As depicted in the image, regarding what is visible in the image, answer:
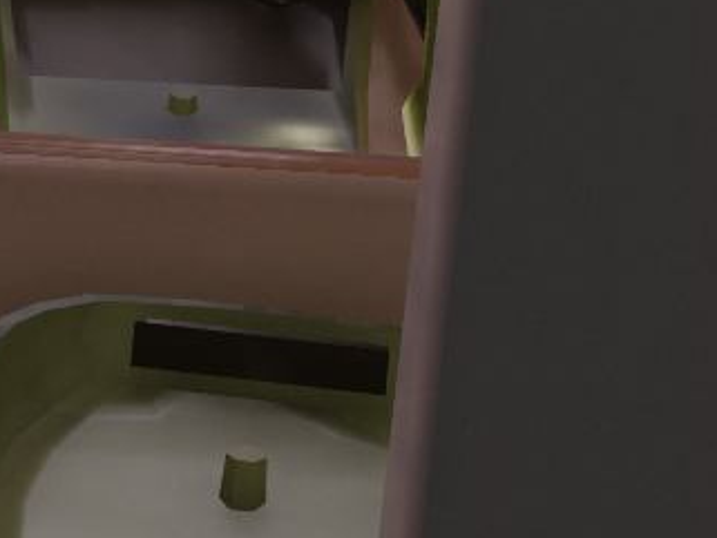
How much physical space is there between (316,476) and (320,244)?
0.84 inches

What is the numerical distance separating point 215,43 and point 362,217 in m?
0.099

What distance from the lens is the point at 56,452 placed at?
1.656ft

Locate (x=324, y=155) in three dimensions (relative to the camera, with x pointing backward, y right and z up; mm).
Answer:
(-509, -3, 10)

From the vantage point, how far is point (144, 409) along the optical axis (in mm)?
509

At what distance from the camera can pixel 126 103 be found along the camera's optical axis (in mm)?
593

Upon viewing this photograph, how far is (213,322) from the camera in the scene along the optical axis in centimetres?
50.6

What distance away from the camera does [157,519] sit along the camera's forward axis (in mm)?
501

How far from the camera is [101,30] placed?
60.2 centimetres

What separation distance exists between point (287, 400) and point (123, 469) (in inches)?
0.67

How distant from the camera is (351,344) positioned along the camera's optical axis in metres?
0.505

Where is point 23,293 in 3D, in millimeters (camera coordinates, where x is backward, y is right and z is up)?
(-508, -31, -2)

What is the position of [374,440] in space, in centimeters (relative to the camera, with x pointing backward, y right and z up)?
(-50.8, 0.1, -1.6)

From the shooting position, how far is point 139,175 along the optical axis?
0.505 metres

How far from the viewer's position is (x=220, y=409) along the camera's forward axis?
20.06 inches

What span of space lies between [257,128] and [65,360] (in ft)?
0.293

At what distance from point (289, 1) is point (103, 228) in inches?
3.85
